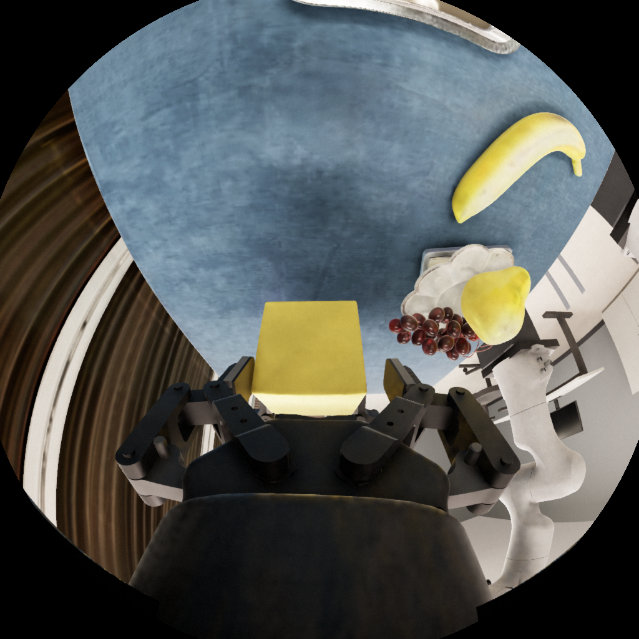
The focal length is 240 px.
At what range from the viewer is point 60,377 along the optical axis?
0.17m

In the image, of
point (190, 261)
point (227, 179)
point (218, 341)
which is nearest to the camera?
point (227, 179)

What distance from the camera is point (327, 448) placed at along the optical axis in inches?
2.71

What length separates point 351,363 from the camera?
14.4 cm

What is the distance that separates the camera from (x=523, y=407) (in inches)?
14.90

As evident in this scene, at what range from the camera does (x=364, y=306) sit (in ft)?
1.04

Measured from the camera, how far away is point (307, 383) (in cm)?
13.7

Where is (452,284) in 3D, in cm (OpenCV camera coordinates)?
(14.2, -3.7, 22.1)

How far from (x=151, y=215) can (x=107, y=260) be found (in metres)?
0.17

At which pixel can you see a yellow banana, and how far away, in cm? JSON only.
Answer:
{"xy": [477, 182], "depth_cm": 14.0}

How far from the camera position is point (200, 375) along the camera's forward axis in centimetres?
60.0

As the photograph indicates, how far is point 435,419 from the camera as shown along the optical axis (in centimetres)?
9.7

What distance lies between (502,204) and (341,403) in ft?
0.82

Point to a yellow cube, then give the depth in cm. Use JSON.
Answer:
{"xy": [320, 345], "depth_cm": 15.1}

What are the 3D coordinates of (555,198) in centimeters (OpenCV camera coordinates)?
(27.2, -14.0, 14.5)

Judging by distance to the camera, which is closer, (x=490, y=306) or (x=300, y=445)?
(x=300, y=445)

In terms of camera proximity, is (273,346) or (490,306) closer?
(273,346)

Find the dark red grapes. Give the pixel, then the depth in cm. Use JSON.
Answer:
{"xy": [458, 341], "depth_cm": 25.4}

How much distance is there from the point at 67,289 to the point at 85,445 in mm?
228

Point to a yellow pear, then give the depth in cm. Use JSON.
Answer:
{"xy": [501, 293], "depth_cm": 16.6}

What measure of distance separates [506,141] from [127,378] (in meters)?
0.59
